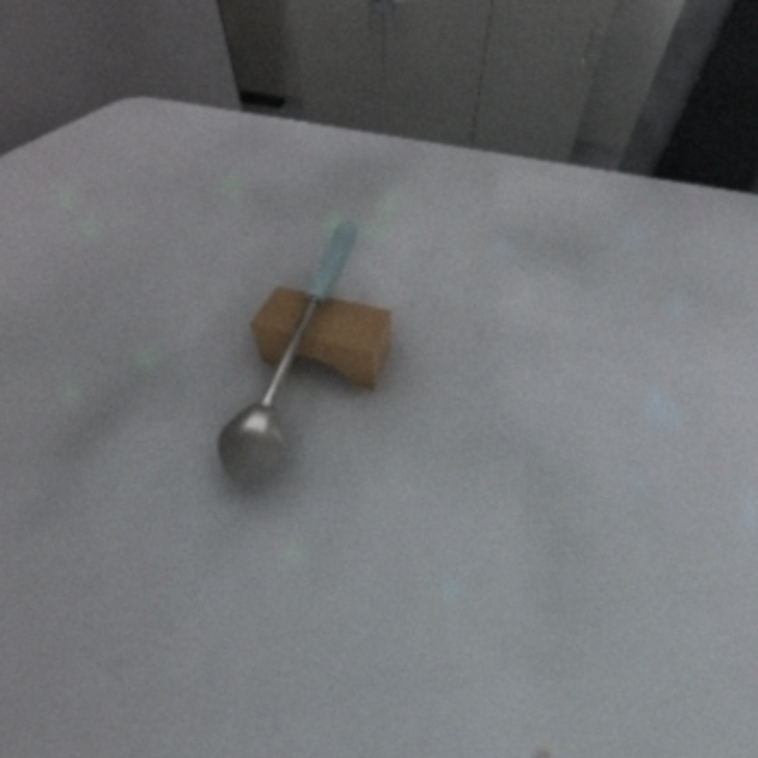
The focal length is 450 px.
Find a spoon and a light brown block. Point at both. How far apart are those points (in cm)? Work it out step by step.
Spoon: at (250, 441), depth ≈ 16.6 cm
Light brown block: at (368, 350), depth ≈ 19.2 cm
Difference across the image ≈ 5.5 cm
Depth difference = 19.2 − 16.6 = 2.6 cm
Distance = √(difference across the image² + depth difference²) = √(5.5² + 2.6²) = 6.1 cm
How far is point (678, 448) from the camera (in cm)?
19.1
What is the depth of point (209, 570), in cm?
15.9
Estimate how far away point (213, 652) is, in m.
0.143
